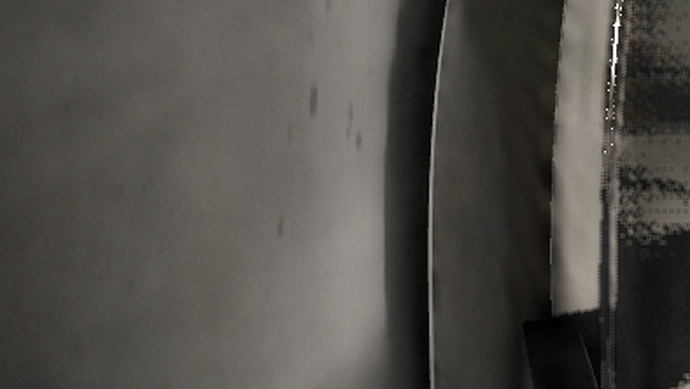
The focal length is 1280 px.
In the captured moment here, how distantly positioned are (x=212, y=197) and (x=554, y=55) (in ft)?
0.162

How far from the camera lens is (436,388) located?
17.6 centimetres

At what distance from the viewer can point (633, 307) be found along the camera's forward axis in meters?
0.153

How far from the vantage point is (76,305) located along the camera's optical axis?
0.116m

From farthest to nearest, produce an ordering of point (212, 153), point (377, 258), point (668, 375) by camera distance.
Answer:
point (377, 258) → point (668, 375) → point (212, 153)

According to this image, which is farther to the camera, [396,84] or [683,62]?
[396,84]

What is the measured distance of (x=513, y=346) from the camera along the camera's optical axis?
167 millimetres

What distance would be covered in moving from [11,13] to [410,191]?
0.291ft

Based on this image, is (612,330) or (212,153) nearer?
(212,153)

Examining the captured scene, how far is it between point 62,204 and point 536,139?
0.224ft

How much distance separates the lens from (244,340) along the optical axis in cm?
14.4

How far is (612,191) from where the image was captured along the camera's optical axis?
0.497 ft

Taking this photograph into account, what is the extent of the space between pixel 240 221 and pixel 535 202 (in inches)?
1.60

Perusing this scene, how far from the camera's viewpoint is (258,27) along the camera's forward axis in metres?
0.140

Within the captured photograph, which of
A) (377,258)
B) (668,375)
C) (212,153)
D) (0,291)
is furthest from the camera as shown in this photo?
(377,258)

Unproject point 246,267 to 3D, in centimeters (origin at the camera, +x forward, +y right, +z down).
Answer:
(14.3, -1.1, 0.8)

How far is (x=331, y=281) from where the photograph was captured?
163 mm

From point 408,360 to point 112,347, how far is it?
75 mm

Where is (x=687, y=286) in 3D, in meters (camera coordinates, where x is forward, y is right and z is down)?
(0.150, 0.041, 0.011)

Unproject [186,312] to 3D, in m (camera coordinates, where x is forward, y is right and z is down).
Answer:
(0.132, -0.016, 0.012)

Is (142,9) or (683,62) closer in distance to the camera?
(142,9)

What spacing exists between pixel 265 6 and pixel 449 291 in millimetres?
50

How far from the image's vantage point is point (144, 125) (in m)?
0.123
